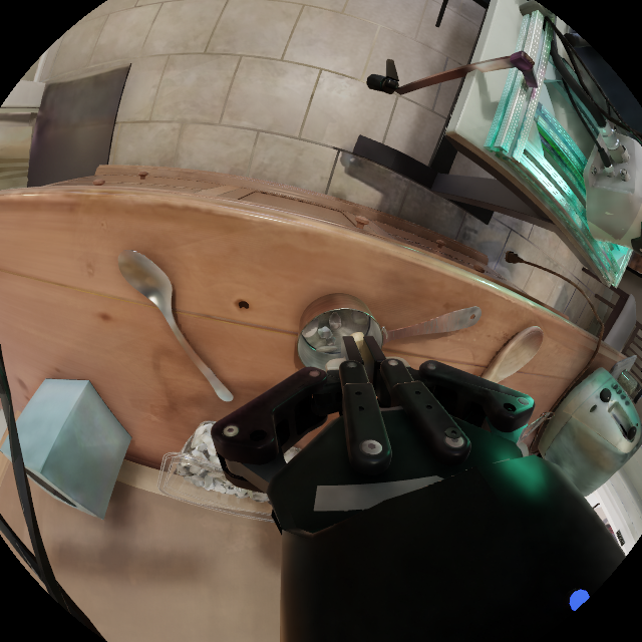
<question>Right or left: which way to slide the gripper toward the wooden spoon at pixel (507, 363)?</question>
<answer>right</answer>
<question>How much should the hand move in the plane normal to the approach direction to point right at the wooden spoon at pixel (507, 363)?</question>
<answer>right: 0.19 m, down: 0.05 m</answer>
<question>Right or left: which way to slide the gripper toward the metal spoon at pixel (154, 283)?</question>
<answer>left</answer>
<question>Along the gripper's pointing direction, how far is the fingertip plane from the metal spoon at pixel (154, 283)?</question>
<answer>about 0.03 m</answer>
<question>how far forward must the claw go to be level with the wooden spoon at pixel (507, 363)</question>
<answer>about 0.06 m</answer>
